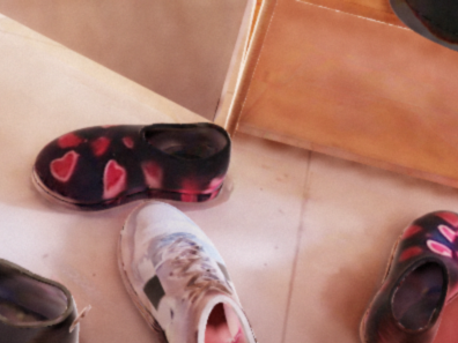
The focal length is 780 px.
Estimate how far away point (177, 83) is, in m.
0.789
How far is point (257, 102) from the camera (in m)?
0.903
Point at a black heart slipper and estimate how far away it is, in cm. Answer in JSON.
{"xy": [65, 161], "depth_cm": 78.9}
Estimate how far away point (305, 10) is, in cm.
101.9
